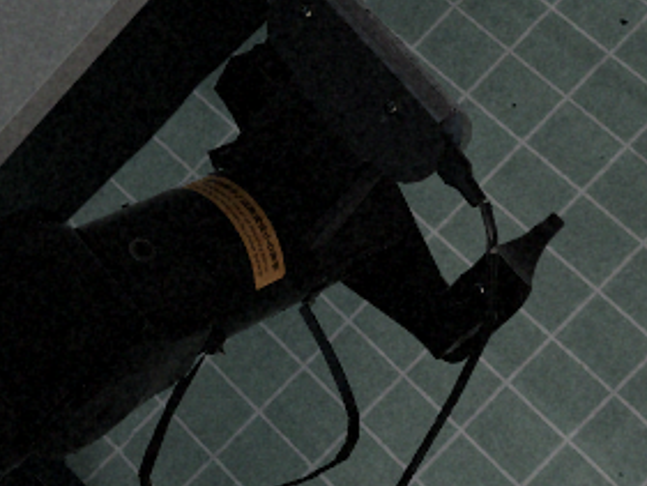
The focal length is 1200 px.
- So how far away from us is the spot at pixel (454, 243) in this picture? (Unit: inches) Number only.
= 29.5
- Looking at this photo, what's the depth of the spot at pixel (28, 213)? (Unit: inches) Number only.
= 14.7
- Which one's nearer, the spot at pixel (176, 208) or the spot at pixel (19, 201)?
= spot at pixel (176, 208)
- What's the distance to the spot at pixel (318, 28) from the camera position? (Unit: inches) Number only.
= 15.9
